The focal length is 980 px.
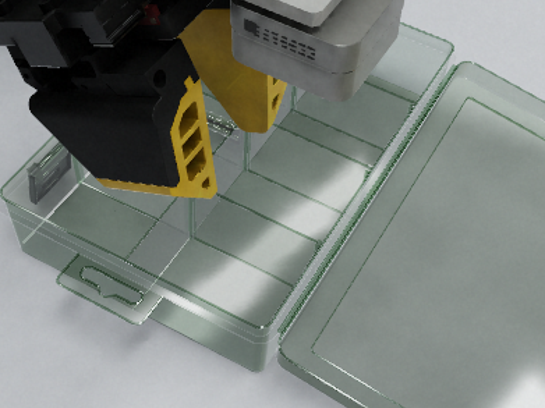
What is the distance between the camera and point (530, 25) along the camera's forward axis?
0.55 metres

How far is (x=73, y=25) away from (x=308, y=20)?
7.6 cm

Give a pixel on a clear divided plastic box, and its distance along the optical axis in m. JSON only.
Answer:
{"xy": [541, 266], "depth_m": 0.432}

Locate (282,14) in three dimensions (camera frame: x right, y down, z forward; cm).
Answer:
(0.3, -5.2, 27.0)

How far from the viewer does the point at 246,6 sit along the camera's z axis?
0.908 ft

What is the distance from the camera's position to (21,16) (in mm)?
314

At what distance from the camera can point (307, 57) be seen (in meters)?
0.28

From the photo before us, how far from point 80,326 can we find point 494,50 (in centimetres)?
27.3

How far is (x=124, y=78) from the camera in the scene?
0.31 metres

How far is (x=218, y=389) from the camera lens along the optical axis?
402 millimetres

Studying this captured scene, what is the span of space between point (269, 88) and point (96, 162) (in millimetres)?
74

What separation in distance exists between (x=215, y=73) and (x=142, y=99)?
76 mm

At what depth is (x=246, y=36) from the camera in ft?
0.94

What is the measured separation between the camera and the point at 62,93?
13.26 inches

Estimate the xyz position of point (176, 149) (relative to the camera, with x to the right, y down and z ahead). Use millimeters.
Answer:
(-32, -18, 327)
